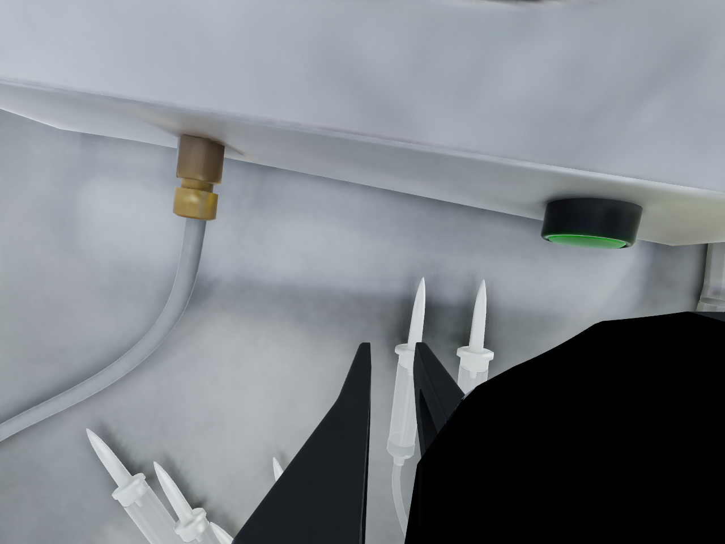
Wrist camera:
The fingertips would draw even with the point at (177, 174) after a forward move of 2.5 centimetres.
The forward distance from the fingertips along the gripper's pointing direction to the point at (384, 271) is 4.6 centimetres.
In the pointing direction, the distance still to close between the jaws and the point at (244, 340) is 3.2 centimetres.
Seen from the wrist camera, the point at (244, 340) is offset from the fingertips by 6.3 centimetres left.
